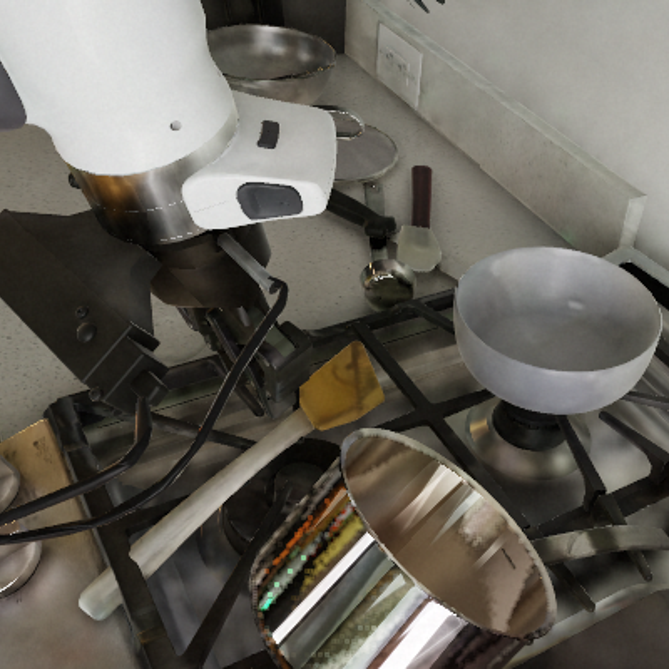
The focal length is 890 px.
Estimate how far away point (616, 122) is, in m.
0.962
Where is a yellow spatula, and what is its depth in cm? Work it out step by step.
Location: (335, 380)
Endpoints: (132, 560), (372, 367)
Apparent span = √((372 − 132)² + (560 − 367)²) = 308 px
Real span ≈ 24.3 cm
Depth = focal length × real span ÷ apparent span = 890 × 24.3 ÷ 308 = 70.2 cm
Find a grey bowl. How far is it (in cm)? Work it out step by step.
Location: (602, 337)
Endpoints: (454, 331), (660, 331)
Apparent span = 660 − 454 = 206 px
Real span ≈ 17.8 cm
Depth = focal length × real span ÷ apparent span = 890 × 17.8 ÷ 206 = 76.9 cm
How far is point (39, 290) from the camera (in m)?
0.433
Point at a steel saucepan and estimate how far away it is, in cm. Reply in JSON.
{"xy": [442, 591], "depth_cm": 60.2}
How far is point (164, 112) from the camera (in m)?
0.398
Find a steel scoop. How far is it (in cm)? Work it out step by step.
Location: (385, 290)
Endpoints: (359, 281), (404, 263)
Apparent span = √((404 − 359)² + (281 − 263)²) = 48 px
Real span ≈ 4.8 cm
Depth = focal length × real span ÷ apparent span = 890 × 4.8 ÷ 48 = 89.0 cm
